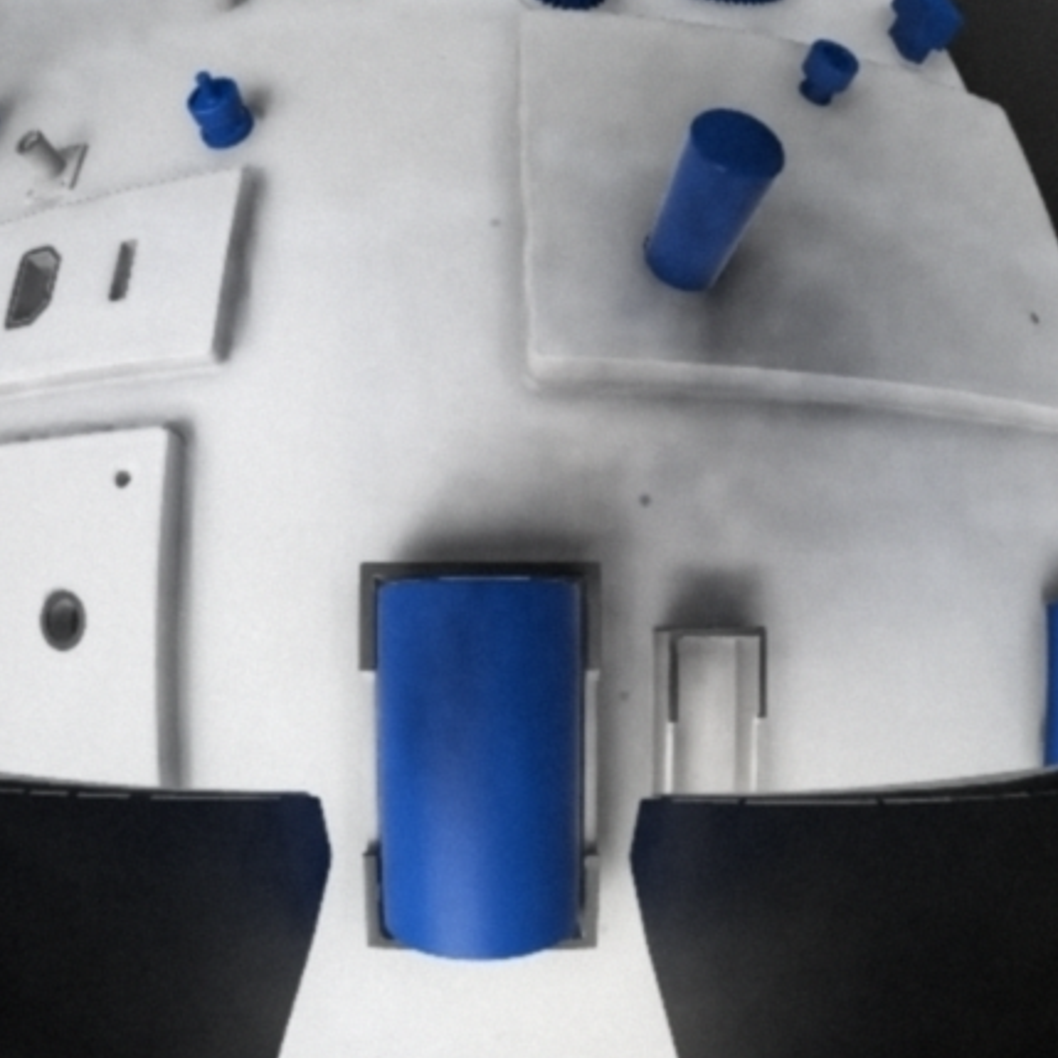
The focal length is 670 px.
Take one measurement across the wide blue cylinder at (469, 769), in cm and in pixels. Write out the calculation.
Actual span ≈ 3.1 cm
Edges: (380, 769), (579, 769)
Span in the image = 579 − 380 = 199 px
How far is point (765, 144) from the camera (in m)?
0.084
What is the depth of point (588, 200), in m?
0.121
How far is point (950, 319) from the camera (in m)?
0.119
